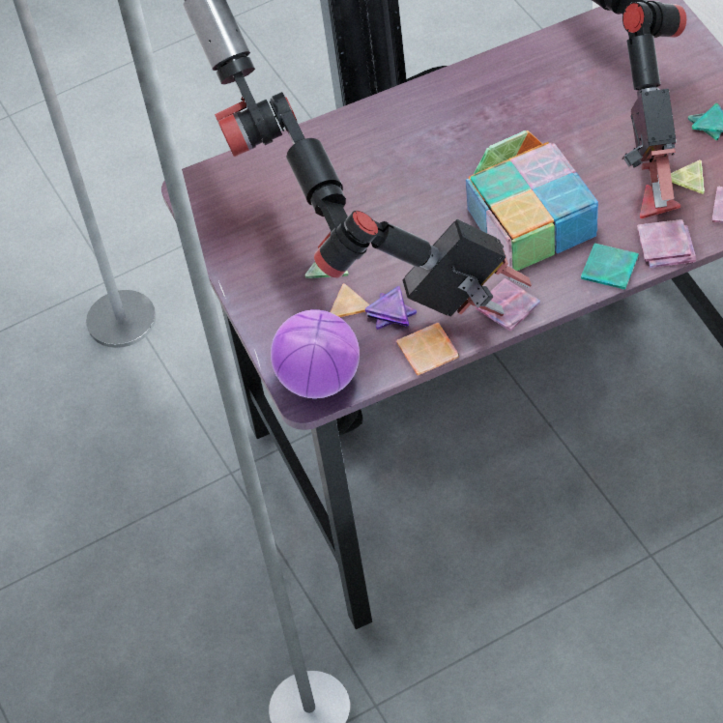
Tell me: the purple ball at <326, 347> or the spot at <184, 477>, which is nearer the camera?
the purple ball at <326, 347>

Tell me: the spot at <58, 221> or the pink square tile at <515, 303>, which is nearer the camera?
the pink square tile at <515, 303>

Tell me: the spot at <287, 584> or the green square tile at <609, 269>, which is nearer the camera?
the green square tile at <609, 269>

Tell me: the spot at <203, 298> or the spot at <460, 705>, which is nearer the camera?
the spot at <203, 298>

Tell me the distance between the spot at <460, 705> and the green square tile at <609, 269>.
0.89 m

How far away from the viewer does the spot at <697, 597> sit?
3.40 m

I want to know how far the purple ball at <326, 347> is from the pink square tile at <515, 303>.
0.35 m

